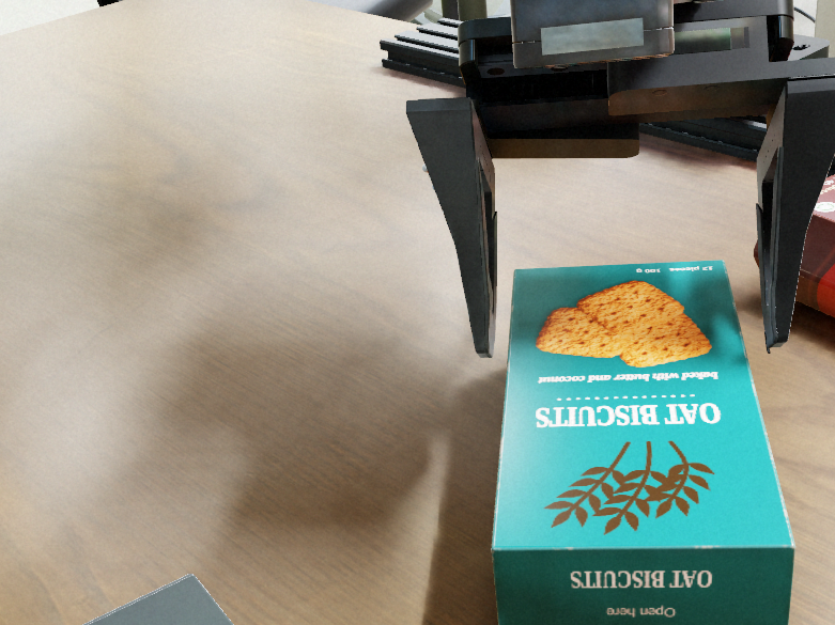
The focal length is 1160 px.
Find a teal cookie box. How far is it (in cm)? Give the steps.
Location: (675, 503)
Opposite edges: (499, 458), (772, 458)
Apparent size = 772 - 499 = 273 px
Physical size ≈ 7.7 cm
Distance = focal length · physical size / apparent size = 1160 · 7.7 / 273 = 32.7 cm
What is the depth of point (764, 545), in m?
0.296
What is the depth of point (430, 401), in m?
0.443
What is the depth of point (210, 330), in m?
0.509
